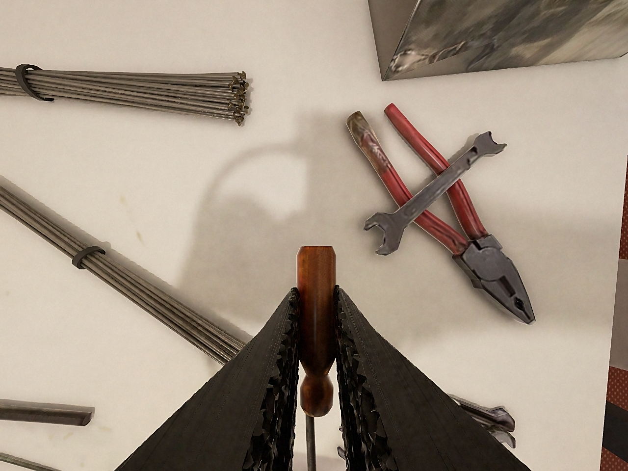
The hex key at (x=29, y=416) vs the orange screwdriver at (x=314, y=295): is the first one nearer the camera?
No.
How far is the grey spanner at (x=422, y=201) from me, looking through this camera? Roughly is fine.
16cm.
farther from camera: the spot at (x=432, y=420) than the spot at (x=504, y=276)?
No.
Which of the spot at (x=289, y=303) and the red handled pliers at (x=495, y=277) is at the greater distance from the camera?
The red handled pliers at (x=495, y=277).
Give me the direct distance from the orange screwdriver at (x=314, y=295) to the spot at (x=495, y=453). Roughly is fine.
6cm.
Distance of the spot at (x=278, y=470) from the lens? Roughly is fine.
6cm.
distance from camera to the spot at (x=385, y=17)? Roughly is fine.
16cm.
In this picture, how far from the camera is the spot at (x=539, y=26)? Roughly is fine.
15cm.
